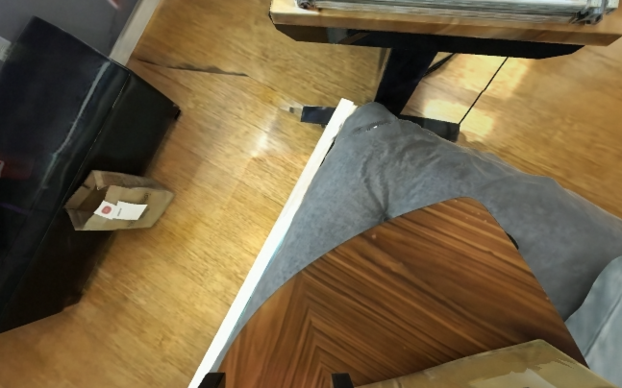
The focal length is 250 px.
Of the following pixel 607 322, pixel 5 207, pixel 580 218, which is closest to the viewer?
pixel 607 322

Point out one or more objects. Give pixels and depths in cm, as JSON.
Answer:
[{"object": "paper bag", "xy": [100, 202], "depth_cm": 108.5}]

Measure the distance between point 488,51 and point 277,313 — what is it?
2.101 ft

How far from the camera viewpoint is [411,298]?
228 mm

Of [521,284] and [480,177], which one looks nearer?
[521,284]

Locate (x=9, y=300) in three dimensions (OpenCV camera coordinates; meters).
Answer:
(-1.173, 0.416, 0.911)

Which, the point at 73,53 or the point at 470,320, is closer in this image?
the point at 470,320

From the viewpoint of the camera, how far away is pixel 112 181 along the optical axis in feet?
3.430

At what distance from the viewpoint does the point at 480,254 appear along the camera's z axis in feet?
0.740

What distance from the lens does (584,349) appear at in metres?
0.521

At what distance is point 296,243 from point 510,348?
0.564 m

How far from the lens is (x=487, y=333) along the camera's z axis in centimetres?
21.8

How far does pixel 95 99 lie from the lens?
0.907 metres

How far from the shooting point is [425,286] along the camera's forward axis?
22.8cm

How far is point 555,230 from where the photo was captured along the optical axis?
0.642 meters

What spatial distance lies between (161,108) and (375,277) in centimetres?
130.9

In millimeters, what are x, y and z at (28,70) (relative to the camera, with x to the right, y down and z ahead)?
(-1062, -459, 923)

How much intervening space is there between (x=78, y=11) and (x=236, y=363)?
1647mm
